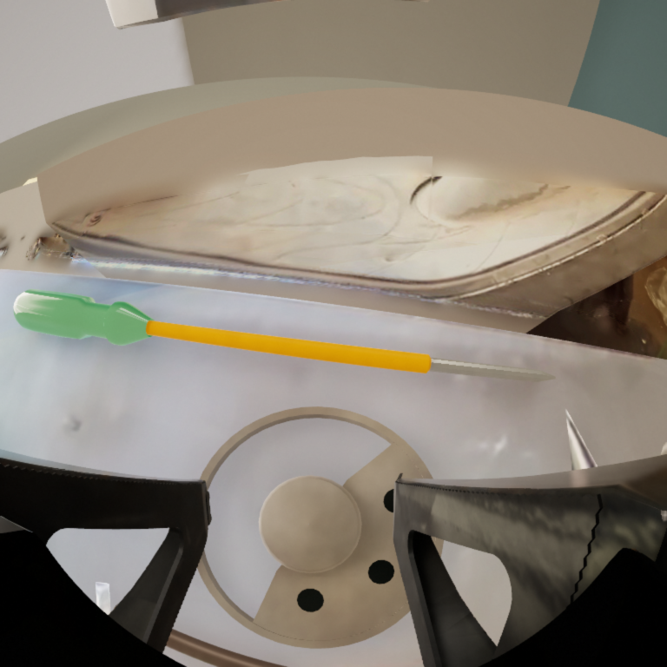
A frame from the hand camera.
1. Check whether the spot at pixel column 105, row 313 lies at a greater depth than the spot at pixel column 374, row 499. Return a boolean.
True
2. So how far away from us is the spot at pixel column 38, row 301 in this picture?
13.0 centimetres
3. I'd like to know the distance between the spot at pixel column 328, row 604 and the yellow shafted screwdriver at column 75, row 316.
15.8 centimetres
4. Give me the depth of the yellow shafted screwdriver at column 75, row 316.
12.8 centimetres
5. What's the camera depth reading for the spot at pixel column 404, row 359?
12.4 centimetres
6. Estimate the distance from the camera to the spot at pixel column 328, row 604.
8.6 centimetres
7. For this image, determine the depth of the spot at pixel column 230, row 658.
7.1 centimetres
